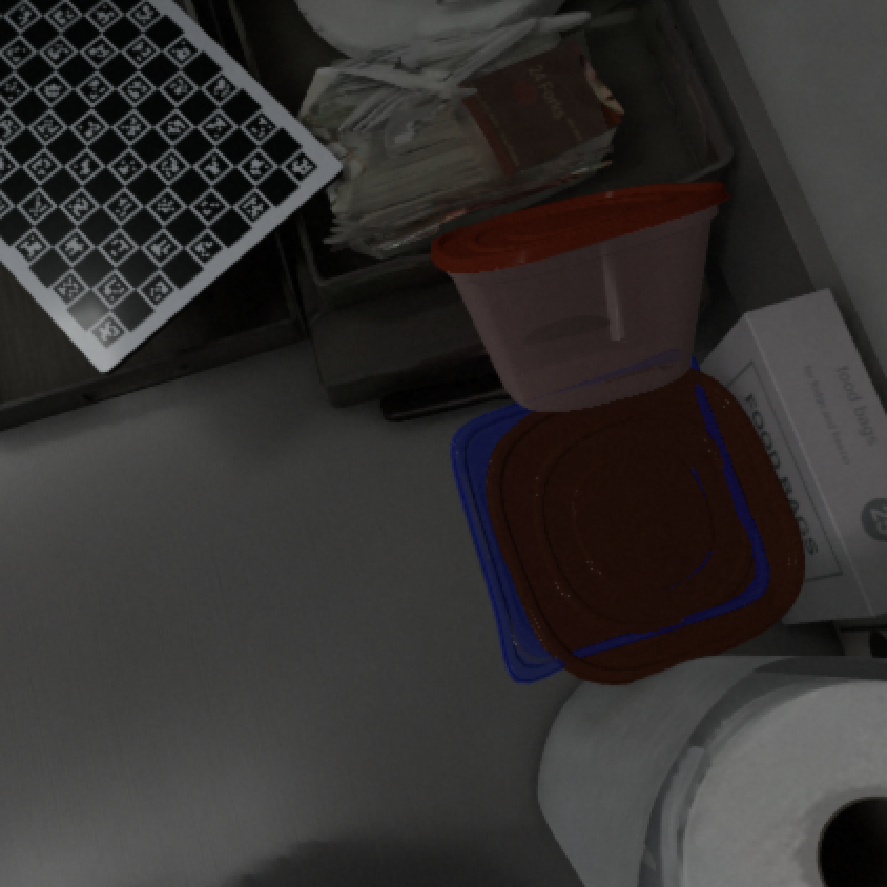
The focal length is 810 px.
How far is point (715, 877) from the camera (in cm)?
26.3
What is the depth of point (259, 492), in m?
0.583
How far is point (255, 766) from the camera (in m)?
0.547
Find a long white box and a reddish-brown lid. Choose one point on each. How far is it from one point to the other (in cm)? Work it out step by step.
Long white box: at (799, 385), depth ≈ 45.3 cm
Reddish-brown lid: at (595, 524), depth ≈ 47.8 cm
Gap in the image plane ≈ 13.5 cm
Depth gap = 47.8 − 45.3 = 2.5 cm
Straight-line distance = √(gap in the image plane² + depth gap²) = √(13.5² + 2.5²) = 13.7 cm
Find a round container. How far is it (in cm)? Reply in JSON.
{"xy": [560, 335], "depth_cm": 43.0}
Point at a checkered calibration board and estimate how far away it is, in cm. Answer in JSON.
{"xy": [59, 45], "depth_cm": 54.2}
